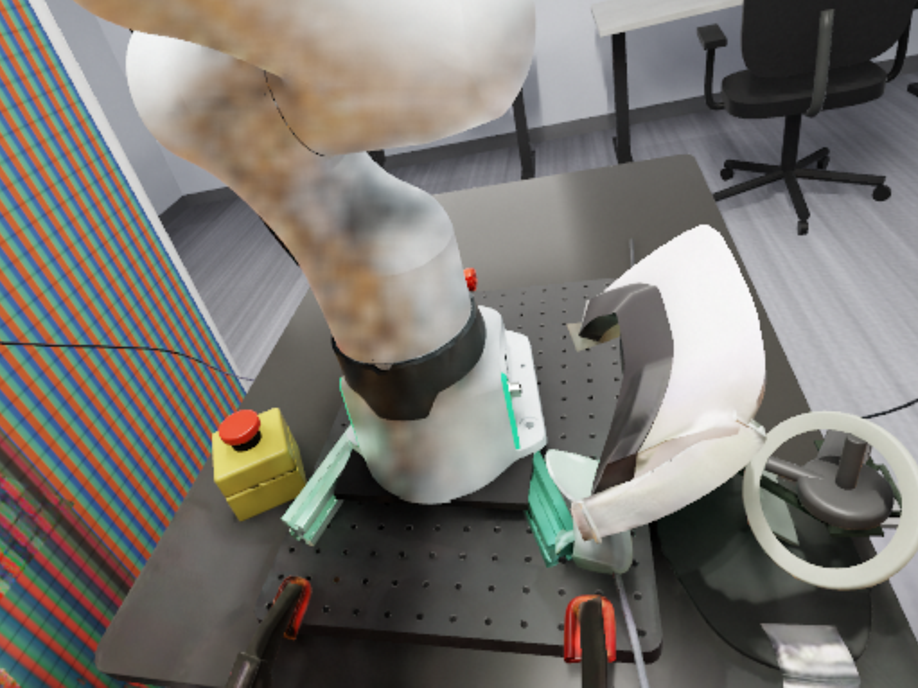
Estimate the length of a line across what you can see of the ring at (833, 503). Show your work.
True size ≈ 9.6 cm
Endpoints: (788, 574), (883, 427)
Size in pixels = √((883 − 788)² + (574 − 427)²) = 175 px
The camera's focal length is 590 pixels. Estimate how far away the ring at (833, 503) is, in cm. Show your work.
Depth = focal length × true size / size in pixels = 590 × 9.6 / 175 = 32.4 cm
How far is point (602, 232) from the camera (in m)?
0.854
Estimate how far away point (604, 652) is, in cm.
36.0
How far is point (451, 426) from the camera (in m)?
0.455
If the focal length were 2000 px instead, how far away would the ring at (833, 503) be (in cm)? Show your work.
Depth = focal length × true size / size in pixels = 2000 × 9.6 / 175 = 109.7 cm
